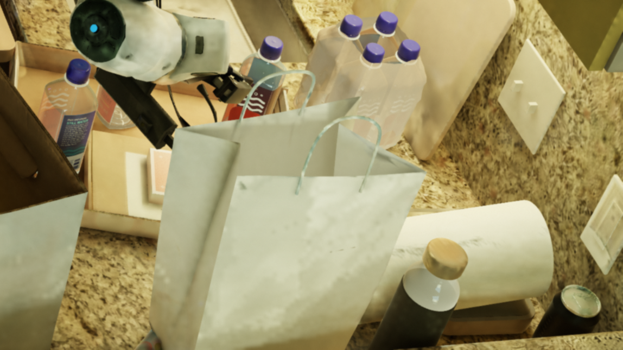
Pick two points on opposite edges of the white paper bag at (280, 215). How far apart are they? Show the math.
True size ≈ 27.4 cm
Opposite edges: (163, 200), (399, 232)
Size in pixels = sqrt((399 - 163)^2 + (232 - 200)^2) = 238 px
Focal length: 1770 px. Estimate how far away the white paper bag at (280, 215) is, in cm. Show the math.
Depth = focal length * true size / size in pixels = 1770 * 27.4 / 238 = 203.8 cm
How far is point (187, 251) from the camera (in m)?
2.07
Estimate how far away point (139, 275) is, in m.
2.29
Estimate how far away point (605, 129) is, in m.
2.32
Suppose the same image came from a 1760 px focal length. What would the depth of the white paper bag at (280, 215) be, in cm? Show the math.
Depth = focal length * true size / size in pixels = 1760 * 27.4 / 238 = 202.6 cm
